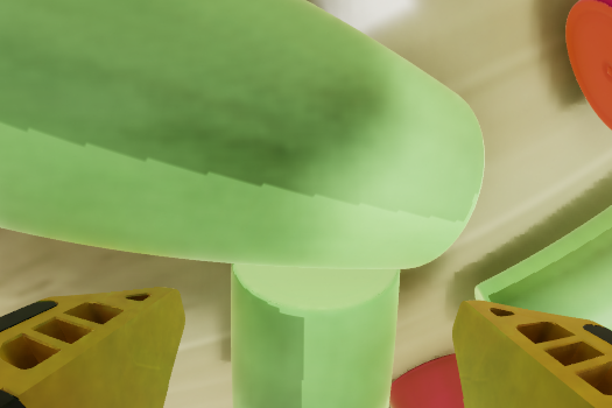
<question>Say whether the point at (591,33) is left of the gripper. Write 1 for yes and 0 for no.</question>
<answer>0</answer>
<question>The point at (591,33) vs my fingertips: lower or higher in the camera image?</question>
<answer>Higher.</answer>
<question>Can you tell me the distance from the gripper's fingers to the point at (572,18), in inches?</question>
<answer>4.3 inches.</answer>
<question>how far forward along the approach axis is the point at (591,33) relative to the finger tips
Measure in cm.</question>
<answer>1.1 centimeters.</answer>
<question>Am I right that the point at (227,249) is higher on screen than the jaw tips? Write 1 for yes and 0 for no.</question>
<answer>1.</answer>
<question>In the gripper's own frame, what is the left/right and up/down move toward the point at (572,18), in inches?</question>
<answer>Right: 2.8 inches and up: 3.2 inches.</answer>
